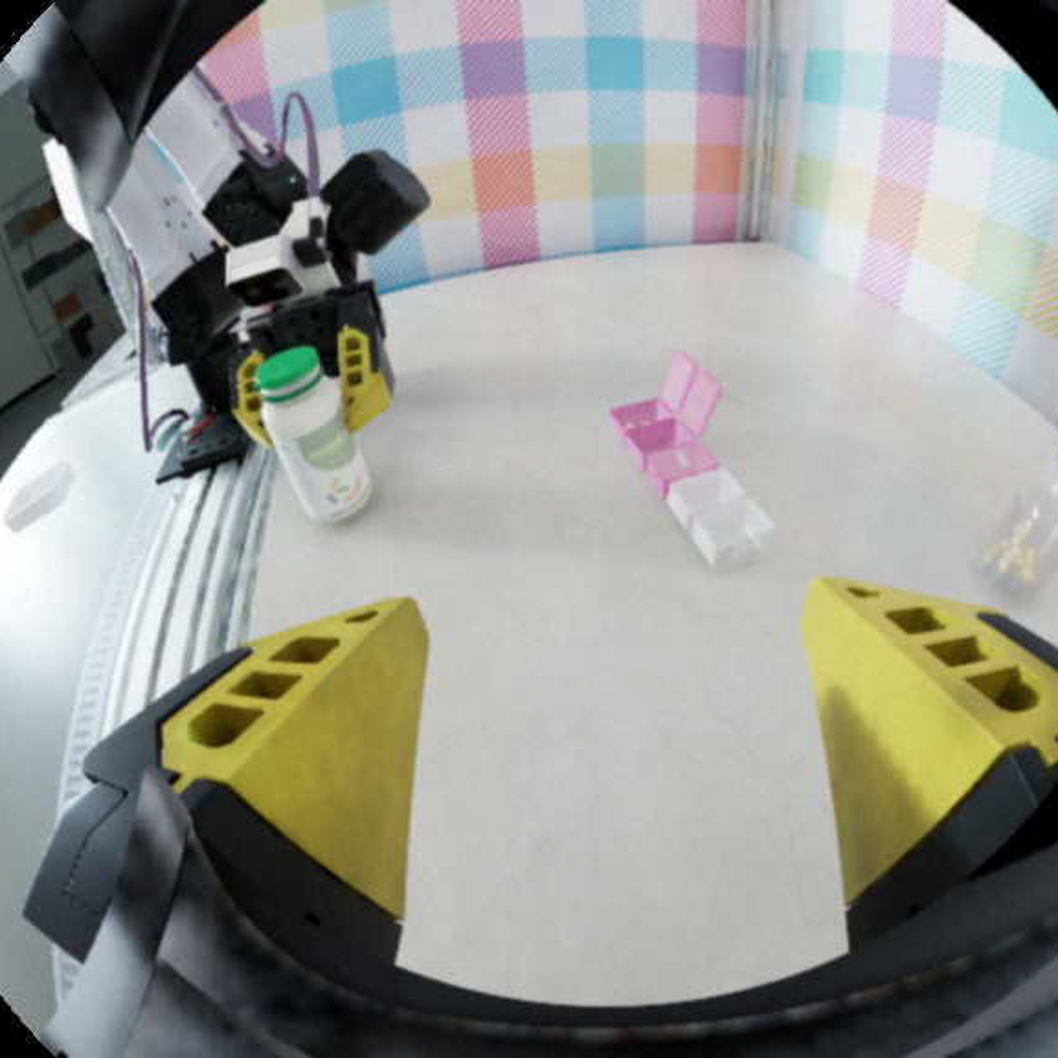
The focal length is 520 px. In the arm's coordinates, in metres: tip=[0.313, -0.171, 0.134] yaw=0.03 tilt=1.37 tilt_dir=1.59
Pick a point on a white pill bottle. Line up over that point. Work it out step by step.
White pill bottle: pixel (337, 456)
Where the gripper would land: (616, 791)
Error right in the picture: about -0.160 m
Error up in the picture: about 0.170 m
Picture right, in the arm's axes = (cos(yaw), sin(yaw)) = (cos(0.03), sin(0.03)) = (1.000, 0.030)
Picture up, in the arm's axes = (-sin(yaw), cos(yaw)) = (-0.030, 1.000)
Move = error right * picture right + error up * picture up = -0.160 * (1.000, 0.030) + 0.170 * (-0.030, 1.000) = (-0.165, 0.165) m
Goal = tip + move = (0.313, -0.171) + (-0.165, 0.165) = (0.148, -0.006) m
Length of the move = sqrt((-0.165)^2 + 0.165^2) = 0.233 m
Lined up to begin with (within 0.02 m)? 0.233 >= 0.02, so no
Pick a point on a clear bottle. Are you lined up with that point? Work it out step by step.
Clear bottle: pixel (1047, 529)
Where the gripper would land: (616, 791)
Error right in the picture: about 0.236 m
Error up in the picture: about 0.080 m
Picture right, in the arm's axes = (cos(yaw), sin(yaw)) = (cos(0.03), sin(0.03)) = (1.000, 0.030)
Picture up, in the arm's axes = (-sin(yaw), cos(yaw)) = (-0.030, 1.000)
Move = error right * picture right + error up * picture up = 0.236 * (1.000, 0.030) + 0.080 * (-0.030, 1.000) = (0.234, 0.087) m
Goal = tip + move = (0.313, -0.171) + (0.234, 0.087) = (0.547, -0.084) m
Length of the move = sqrt(0.234^2 + 0.087^2) = 0.250 m
Lined up (within 0.02 m)? 0.250 >= 0.02, so no
